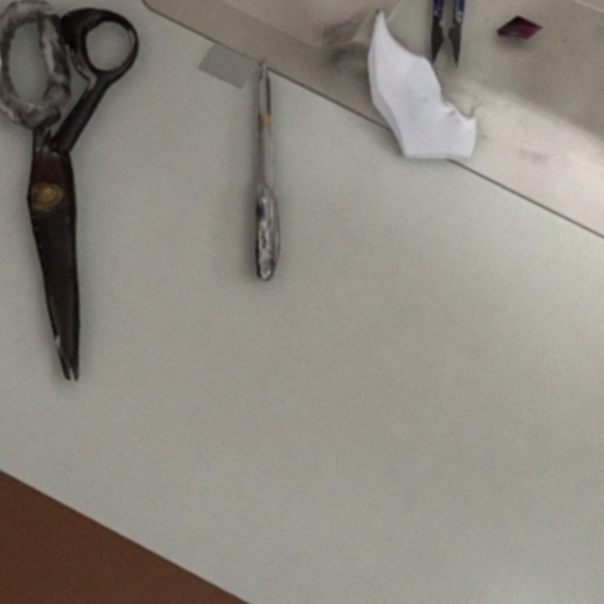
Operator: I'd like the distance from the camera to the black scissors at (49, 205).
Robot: 49.1 centimeters
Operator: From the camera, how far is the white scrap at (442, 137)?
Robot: 52.1 centimeters
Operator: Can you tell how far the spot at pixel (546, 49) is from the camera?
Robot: 56.1 centimeters
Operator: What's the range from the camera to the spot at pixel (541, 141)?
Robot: 53.8 centimeters
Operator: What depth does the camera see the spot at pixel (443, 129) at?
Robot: 52.1 centimeters
